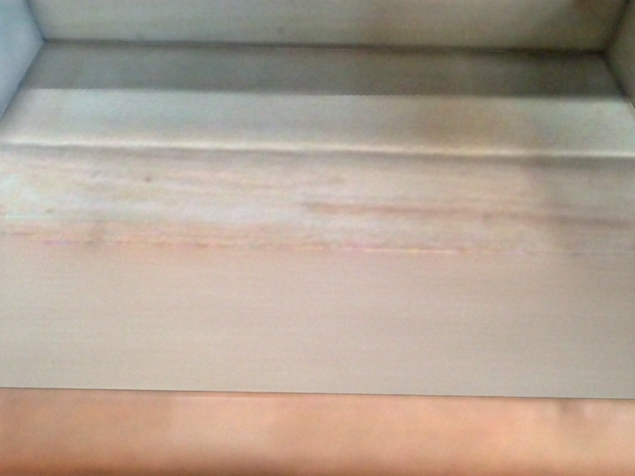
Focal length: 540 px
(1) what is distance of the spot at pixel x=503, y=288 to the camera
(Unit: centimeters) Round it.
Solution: 23 centimeters
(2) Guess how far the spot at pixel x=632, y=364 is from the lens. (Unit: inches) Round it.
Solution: 8 inches
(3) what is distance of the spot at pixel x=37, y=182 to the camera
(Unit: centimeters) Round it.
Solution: 26 centimeters
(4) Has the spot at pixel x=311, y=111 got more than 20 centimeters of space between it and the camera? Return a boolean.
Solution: True
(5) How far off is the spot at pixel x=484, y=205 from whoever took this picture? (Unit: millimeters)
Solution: 259 millimeters
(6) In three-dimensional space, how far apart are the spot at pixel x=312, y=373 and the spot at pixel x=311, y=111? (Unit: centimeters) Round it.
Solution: 16 centimeters
